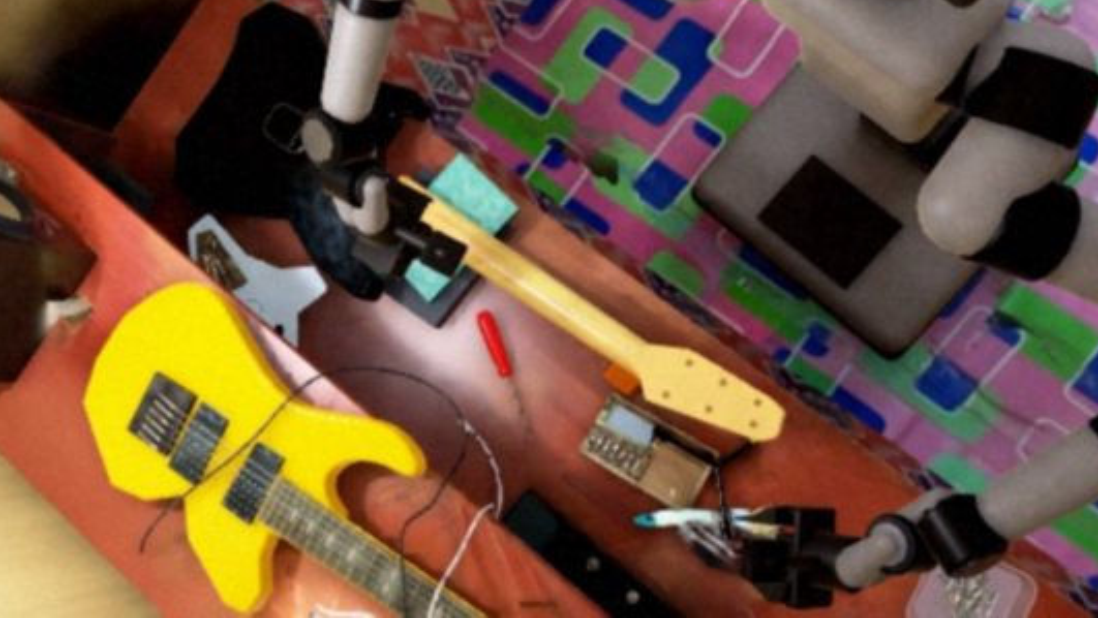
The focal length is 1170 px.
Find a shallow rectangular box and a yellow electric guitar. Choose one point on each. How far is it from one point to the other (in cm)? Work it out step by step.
Shallow rectangular box: at (675, 486), depth ≈ 148.6 cm
Yellow electric guitar: at (149, 437), depth ≈ 137.4 cm
Difference in the image plane ≈ 64.2 cm
Depth difference = 148.6 - 137.4 = 11.2 cm
Distance = √(difference in the image plane² + depth difference²) = √(64.2² + 11.2²) = 65.2 cm
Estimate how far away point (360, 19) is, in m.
1.13
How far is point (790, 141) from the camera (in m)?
2.10
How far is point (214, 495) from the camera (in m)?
1.34
